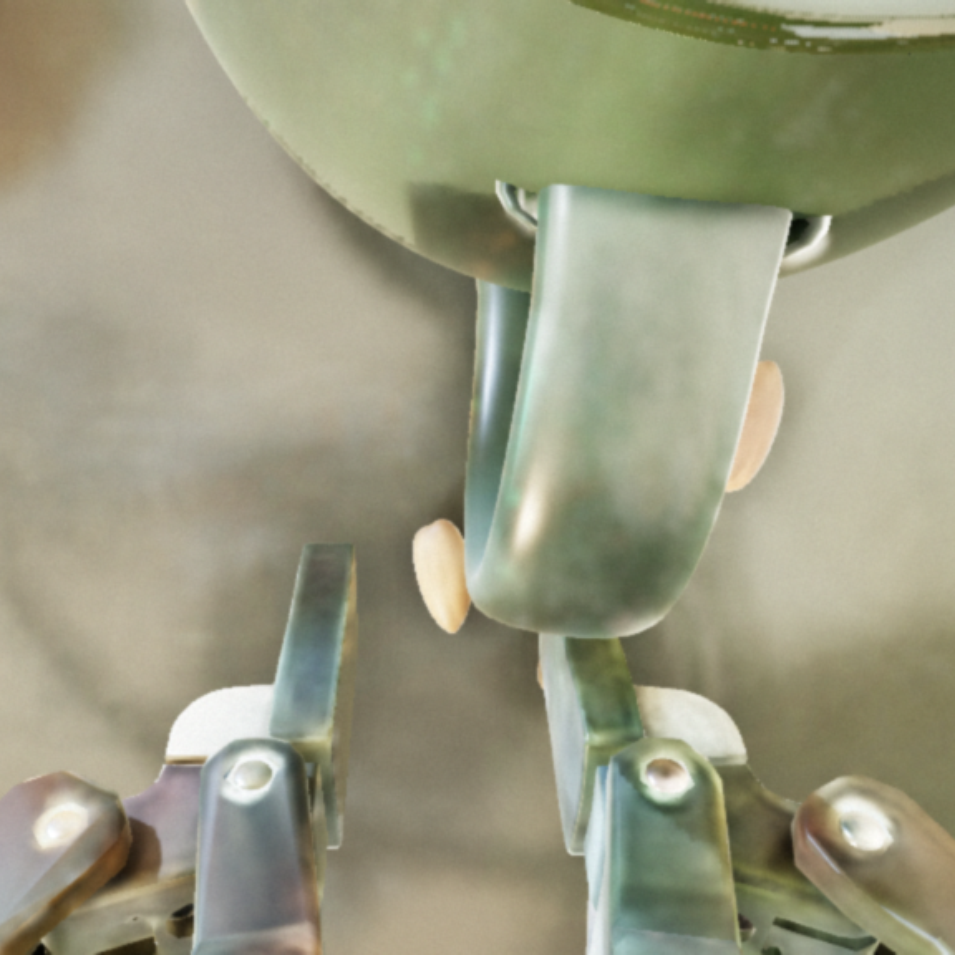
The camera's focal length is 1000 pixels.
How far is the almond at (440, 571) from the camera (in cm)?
16.4
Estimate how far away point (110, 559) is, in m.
0.166
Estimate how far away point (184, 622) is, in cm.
16.7
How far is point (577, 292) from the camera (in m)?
0.072
